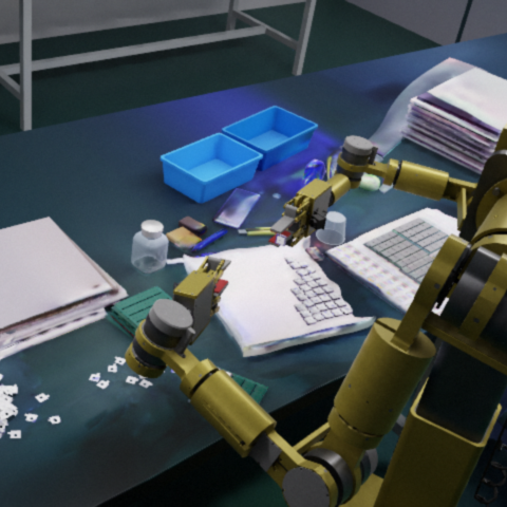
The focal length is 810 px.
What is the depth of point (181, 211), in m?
2.076
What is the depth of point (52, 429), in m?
1.441
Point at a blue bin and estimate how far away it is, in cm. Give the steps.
Position in the image: (210, 167)
Edges: (168, 184), (254, 150)
Apparent size = sqrt((254 - 168)^2 + (184 - 150)^2) = 92 px
Real size: about 26.3 cm
Distance = focal length * real size / apparent size = 810 * 26.3 / 92 = 231.6 cm
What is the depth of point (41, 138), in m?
2.311
